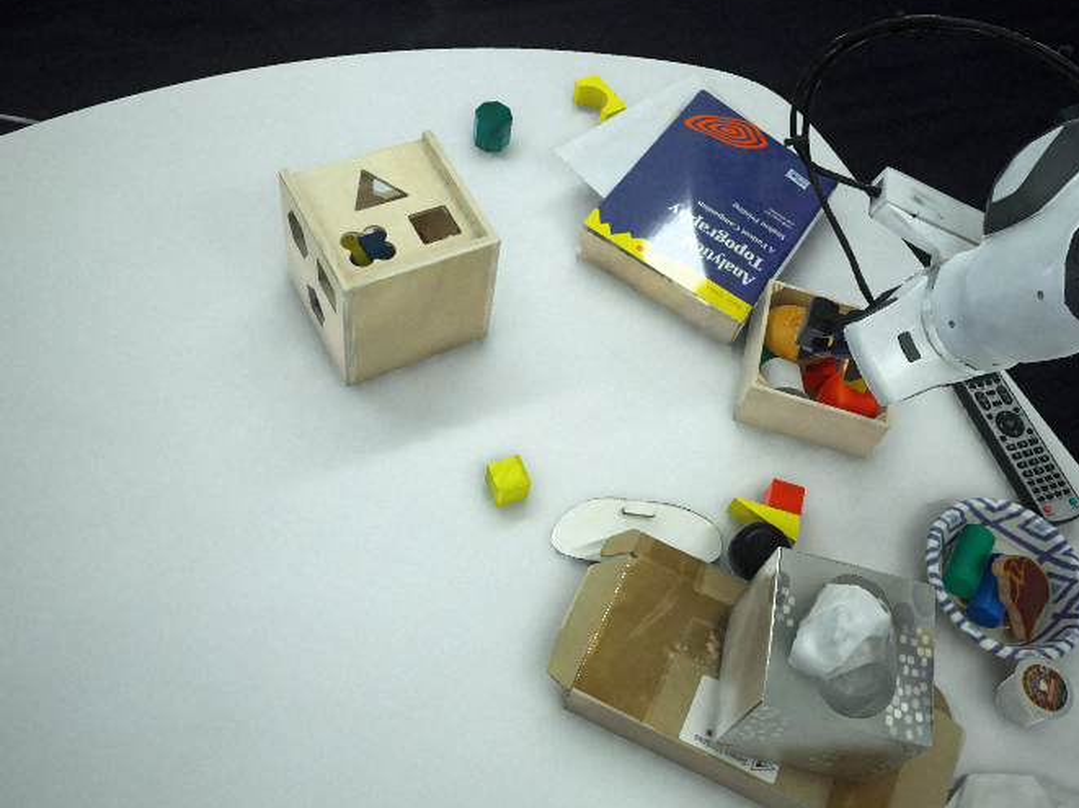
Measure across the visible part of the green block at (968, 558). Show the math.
Physical size ≈ 6.7 cm
Edges: (954, 595), (982, 525)
Size in pixels = sqrt((982 - 954)^2 + (595 - 525)^2) = 75 px
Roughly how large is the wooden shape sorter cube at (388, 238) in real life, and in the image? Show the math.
Physical size ≈ 18.9 cm
Edges: (358, 155), (431, 357)
Size in pixels = sqrt((431 - 358)^2 + (357 - 155)^2) = 215 px
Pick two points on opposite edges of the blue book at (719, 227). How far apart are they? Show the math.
Physical size ≈ 18.7 cm
Edges: (631, 166), (782, 270)
Size in pixels = sqrt((782 - 631)^2 + (270 - 166)^2) = 183 px
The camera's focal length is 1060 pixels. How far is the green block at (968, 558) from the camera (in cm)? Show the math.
Distance from the camera = focal length * physical size / size in pixels = 1060 * 6.7 / 75 = 94.7 cm
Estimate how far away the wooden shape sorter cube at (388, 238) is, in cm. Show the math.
Distance from the camera = focal length * physical size / size in pixels = 1060 * 18.9 / 215 = 93.2 cm
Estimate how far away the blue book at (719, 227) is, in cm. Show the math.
Distance from the camera = focal length * physical size / size in pixels = 1060 * 18.7 / 183 = 108.3 cm
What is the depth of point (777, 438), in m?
0.994
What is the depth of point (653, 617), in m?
0.813
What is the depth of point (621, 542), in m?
0.861
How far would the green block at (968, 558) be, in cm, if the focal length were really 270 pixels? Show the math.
Distance from the camera = focal length * physical size / size in pixels = 270 * 6.7 / 75 = 24.1 cm
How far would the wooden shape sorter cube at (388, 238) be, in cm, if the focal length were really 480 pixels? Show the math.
Distance from the camera = focal length * physical size / size in pixels = 480 * 18.9 / 215 = 42.2 cm
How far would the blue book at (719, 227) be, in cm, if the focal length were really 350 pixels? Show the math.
Distance from the camera = focal length * physical size / size in pixels = 350 * 18.7 / 183 = 35.8 cm
